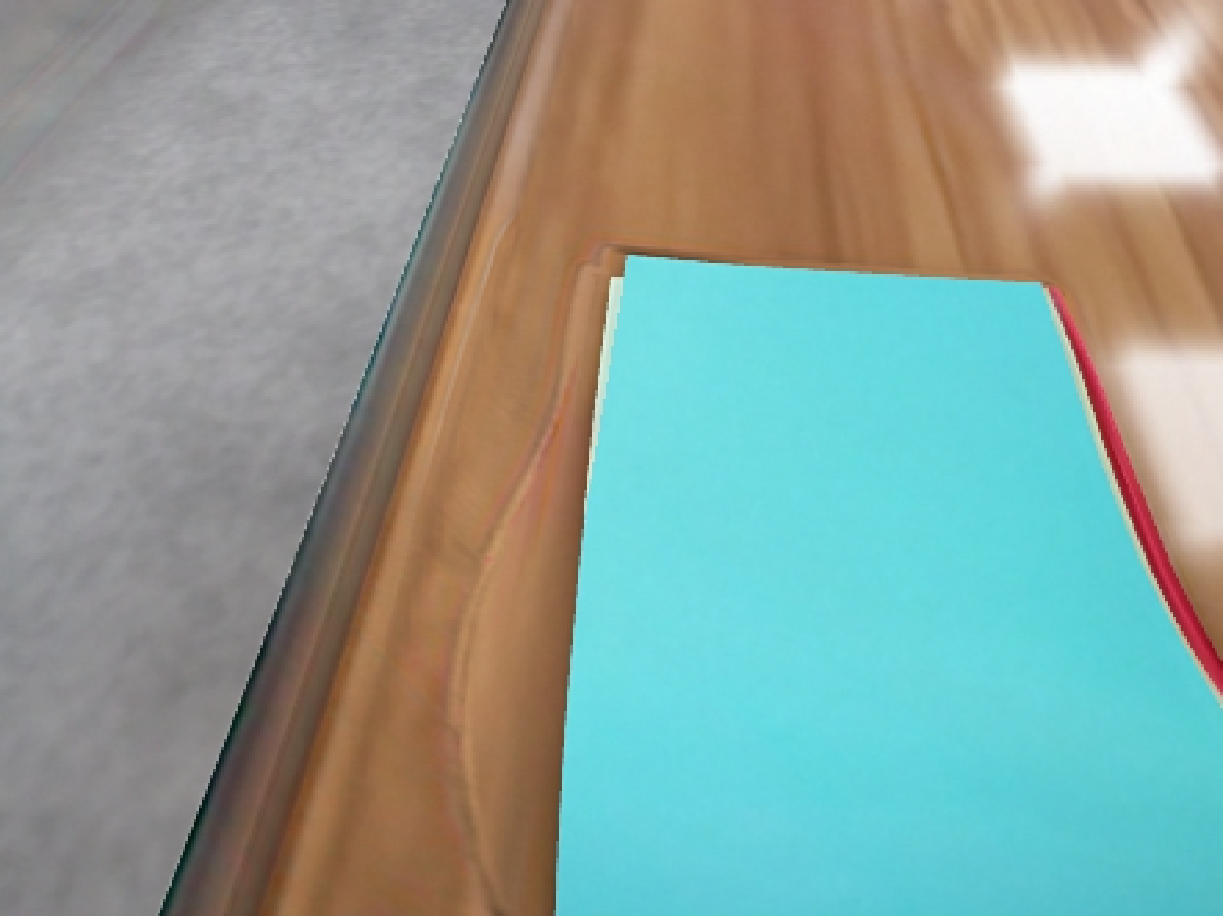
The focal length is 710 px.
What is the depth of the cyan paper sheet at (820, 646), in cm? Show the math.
Actual size: about 21.6 cm
Endpoints: (573, 630), (1200, 672)
Size in pixels = sqrt((1200 - 573)^2 + (672 - 630)^2) = 628 px
Depth = focal length * actual size / size in pixels = 710 * 21.6 / 628 = 24.4 cm
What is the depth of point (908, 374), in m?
0.34
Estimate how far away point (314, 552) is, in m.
0.28
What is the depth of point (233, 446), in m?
1.11
